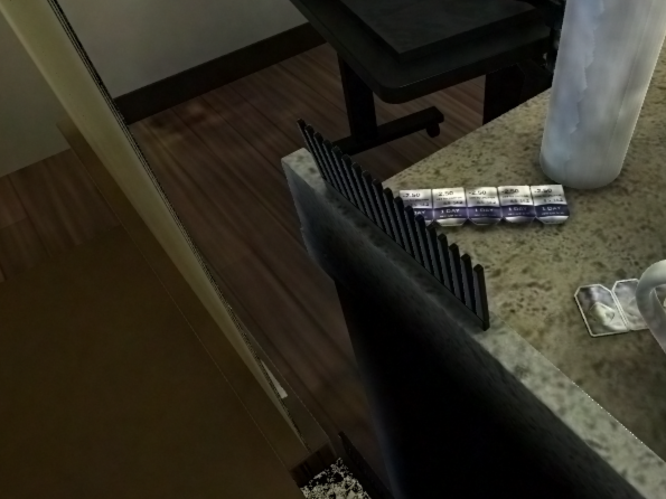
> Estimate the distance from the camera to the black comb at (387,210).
28.3cm
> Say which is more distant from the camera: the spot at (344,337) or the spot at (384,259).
The spot at (344,337)
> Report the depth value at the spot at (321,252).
42.6cm
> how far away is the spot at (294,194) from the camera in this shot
40.4cm
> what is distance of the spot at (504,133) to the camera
49.4cm
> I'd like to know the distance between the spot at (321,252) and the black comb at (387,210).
15.0cm
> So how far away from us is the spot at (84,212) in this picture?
192.1cm
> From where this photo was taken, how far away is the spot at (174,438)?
123.5cm
